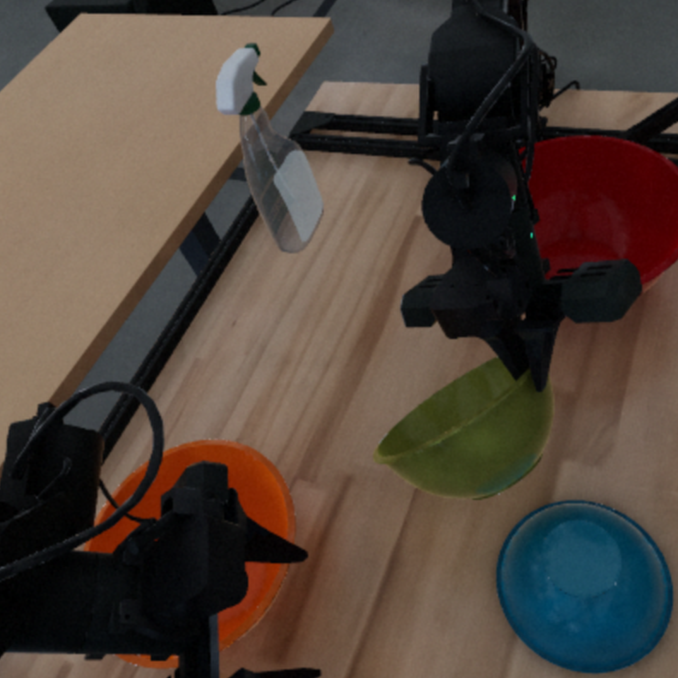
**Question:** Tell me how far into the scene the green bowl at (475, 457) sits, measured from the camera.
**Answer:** It's about 57.6 cm away.

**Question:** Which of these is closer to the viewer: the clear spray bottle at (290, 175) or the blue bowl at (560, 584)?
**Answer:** The blue bowl is closest.

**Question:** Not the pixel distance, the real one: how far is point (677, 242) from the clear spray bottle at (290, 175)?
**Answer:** It's about 48.6 cm.

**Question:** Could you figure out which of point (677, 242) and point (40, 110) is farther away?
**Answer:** It's point (40, 110).

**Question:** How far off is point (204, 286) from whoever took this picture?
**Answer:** 101.5 cm or so.

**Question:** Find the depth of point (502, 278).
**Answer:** About 47.8 cm from the camera.

